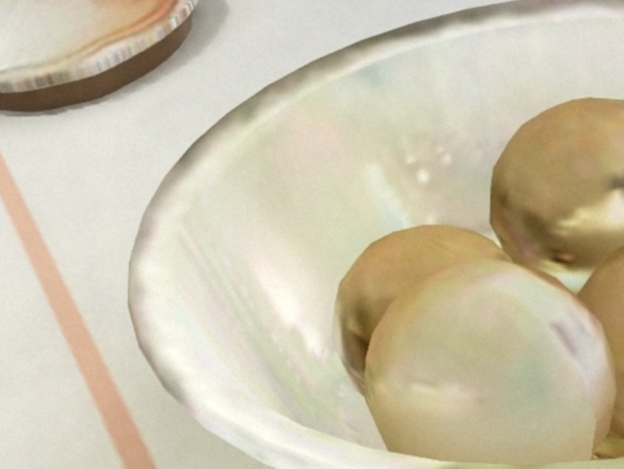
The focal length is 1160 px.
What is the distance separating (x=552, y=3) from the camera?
0.597 feet

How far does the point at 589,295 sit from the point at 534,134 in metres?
0.027

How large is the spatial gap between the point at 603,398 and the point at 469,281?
0.019 m

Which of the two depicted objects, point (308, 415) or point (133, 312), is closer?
point (133, 312)

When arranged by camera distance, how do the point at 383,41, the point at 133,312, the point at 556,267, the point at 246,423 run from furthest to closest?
the point at 383,41, the point at 556,267, the point at 133,312, the point at 246,423

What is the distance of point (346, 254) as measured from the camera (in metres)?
0.181

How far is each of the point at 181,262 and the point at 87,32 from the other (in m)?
0.153

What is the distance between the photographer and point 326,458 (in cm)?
11.3

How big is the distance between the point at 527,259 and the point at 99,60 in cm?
15.3

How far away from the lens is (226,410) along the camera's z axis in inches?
4.78

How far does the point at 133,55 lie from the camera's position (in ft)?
0.947

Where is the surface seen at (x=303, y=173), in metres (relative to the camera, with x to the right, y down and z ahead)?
(-0.001, -0.009, 0.177)

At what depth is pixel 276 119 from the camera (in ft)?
0.573

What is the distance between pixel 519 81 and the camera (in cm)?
18.3

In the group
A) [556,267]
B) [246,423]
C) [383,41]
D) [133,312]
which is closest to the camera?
[246,423]

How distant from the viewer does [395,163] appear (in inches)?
7.25

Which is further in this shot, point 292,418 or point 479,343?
point 292,418

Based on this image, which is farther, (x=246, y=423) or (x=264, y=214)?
(x=264, y=214)

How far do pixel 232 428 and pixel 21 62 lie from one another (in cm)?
19.0

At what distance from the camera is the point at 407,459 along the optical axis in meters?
0.113

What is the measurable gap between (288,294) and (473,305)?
0.156ft

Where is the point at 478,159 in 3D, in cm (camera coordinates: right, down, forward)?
(2.6, -1.2, 18.6)

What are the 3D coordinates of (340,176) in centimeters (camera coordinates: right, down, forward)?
(0.4, -0.9, 18.1)
